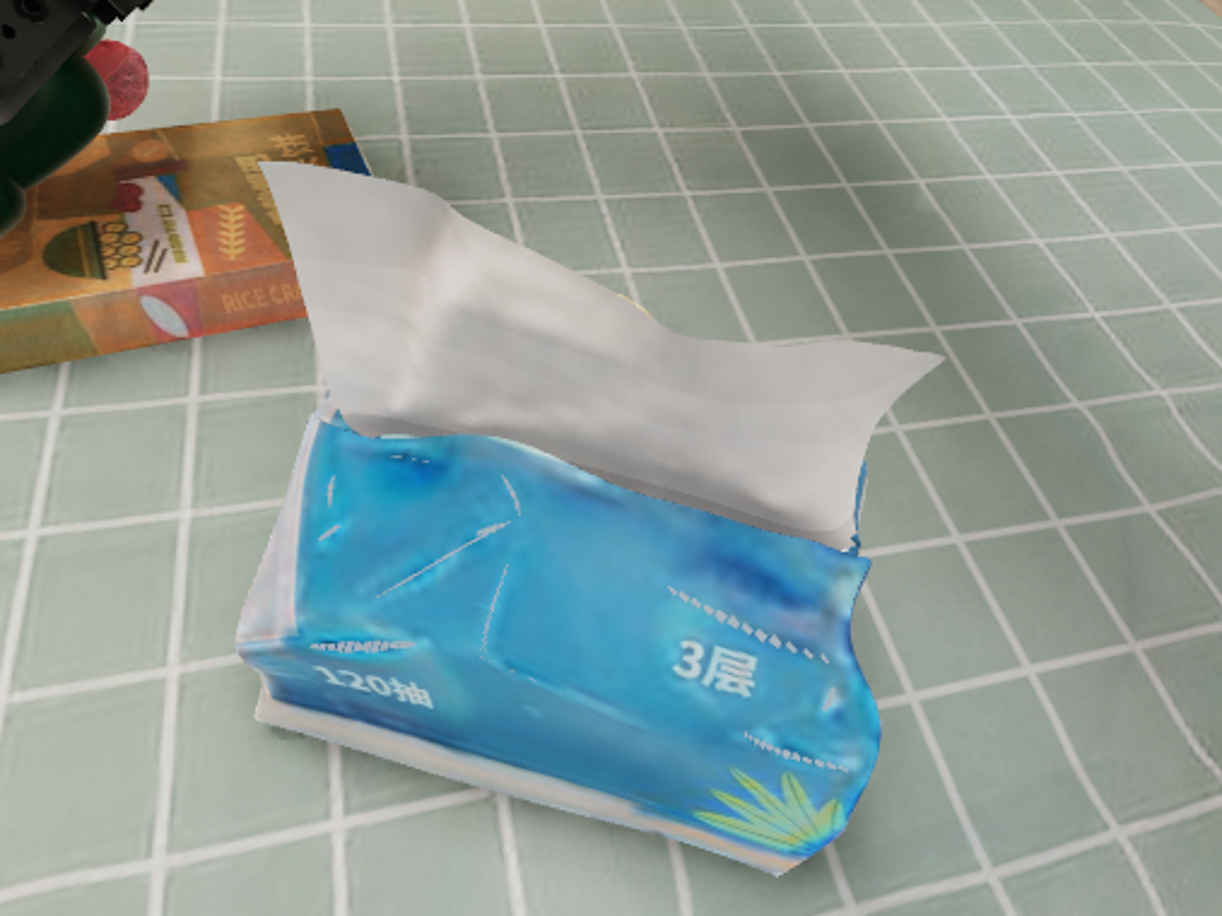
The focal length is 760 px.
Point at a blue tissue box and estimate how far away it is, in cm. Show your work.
Location: (753, 731)
Opposite edges: (282, 508), (867, 682)
Size in the image = sqrt((867 - 282)^2 + (682 - 508)^2) = 610 px
Real size ≈ 12.4 cm
Depth = focal length * real size / size in the image = 760 * 12.4 / 610 = 15.4 cm
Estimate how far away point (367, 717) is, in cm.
17.8
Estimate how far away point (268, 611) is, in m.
0.16
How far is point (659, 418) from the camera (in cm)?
13.4
